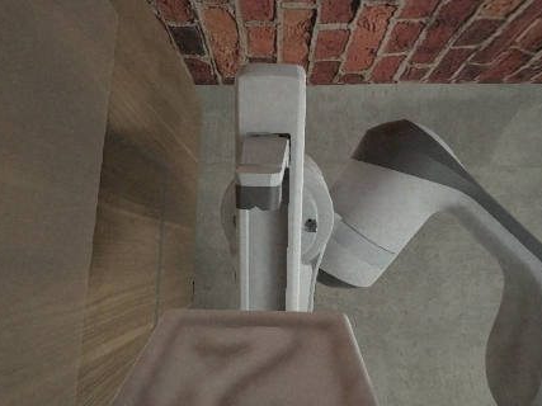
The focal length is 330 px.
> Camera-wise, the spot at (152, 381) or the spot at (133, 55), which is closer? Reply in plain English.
The spot at (152, 381), it seems.
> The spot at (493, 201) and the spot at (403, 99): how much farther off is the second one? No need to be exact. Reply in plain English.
The gap is 58 cm.
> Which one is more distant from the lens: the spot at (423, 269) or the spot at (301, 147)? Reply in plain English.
The spot at (423, 269), I'd say.
